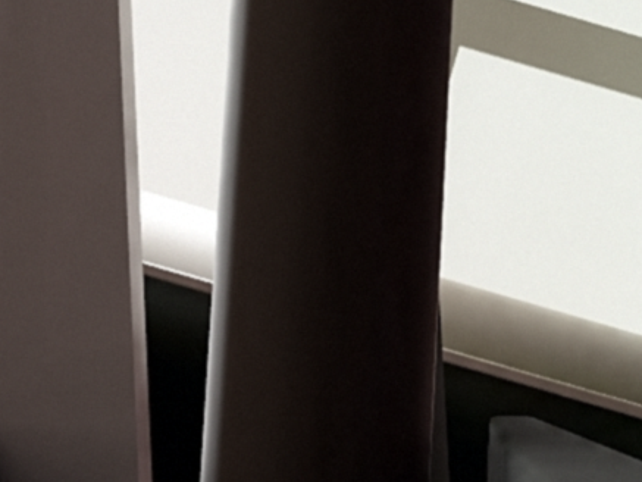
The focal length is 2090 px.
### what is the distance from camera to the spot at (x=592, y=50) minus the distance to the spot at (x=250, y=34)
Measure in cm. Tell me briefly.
By about 166.4 centimeters.

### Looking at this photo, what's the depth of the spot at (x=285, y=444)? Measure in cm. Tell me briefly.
About 10.2 centimeters from the camera.

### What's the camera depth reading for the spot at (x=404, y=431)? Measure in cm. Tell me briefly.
Approximately 10.3 centimeters.

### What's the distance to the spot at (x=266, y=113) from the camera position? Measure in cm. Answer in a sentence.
That's 10.4 centimeters.

